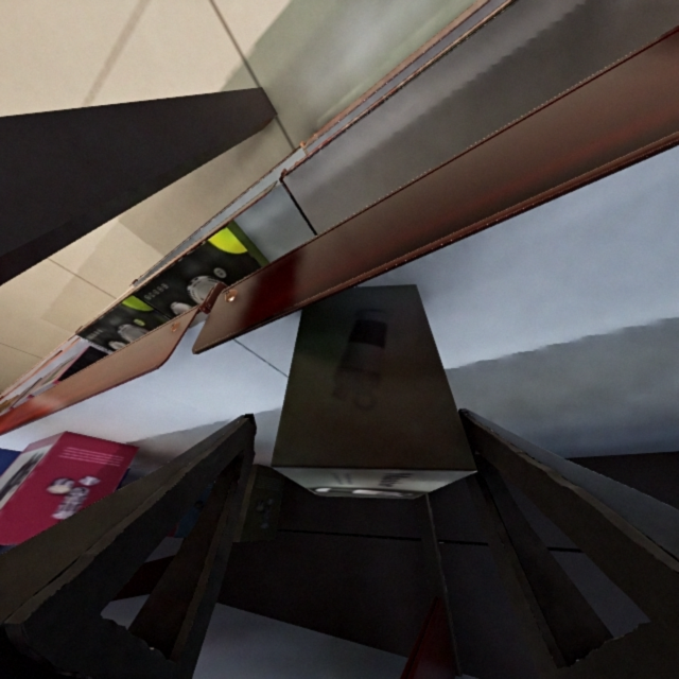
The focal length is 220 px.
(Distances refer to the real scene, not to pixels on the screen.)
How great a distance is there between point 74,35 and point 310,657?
1.39 meters

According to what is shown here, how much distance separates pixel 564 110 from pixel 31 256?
306 mm

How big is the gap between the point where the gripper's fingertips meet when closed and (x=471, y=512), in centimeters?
59.1

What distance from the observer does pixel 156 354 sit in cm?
16.4

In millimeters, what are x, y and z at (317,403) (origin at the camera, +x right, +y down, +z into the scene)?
(-9, 27, 90)

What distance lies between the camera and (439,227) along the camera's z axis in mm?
82

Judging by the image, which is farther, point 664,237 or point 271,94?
point 271,94

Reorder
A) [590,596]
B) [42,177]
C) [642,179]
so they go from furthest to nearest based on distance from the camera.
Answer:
1. [590,596]
2. [42,177]
3. [642,179]

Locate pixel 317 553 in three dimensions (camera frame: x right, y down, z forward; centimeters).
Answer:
(-5.8, 57.0, 58.0)

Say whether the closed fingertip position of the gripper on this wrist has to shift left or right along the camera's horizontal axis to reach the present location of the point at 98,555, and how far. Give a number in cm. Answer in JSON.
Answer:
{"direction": "left", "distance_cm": 4.6}

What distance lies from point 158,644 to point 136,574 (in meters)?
1.06

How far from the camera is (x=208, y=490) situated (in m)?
0.63

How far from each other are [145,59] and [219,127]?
47.3cm

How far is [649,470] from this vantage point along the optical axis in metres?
0.40

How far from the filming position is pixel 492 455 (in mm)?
67

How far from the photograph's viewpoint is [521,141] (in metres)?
0.09

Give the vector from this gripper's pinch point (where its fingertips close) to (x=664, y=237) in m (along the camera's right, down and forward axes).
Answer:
(0.159, -0.088, 0.016)

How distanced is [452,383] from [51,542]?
10.11 inches

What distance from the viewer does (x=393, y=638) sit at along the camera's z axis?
433mm

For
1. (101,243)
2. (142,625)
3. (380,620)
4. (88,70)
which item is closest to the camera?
(142,625)

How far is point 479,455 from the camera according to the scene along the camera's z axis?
80 mm

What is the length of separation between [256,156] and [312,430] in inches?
33.21

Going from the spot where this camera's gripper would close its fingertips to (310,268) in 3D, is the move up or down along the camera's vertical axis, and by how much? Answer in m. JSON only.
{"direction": "up", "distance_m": 0.074}

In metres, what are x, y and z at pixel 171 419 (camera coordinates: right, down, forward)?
(-0.268, 0.127, 0.346)

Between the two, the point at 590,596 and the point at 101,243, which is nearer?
the point at 590,596

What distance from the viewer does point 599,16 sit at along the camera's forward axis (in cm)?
24.0

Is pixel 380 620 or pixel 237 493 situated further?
pixel 380 620
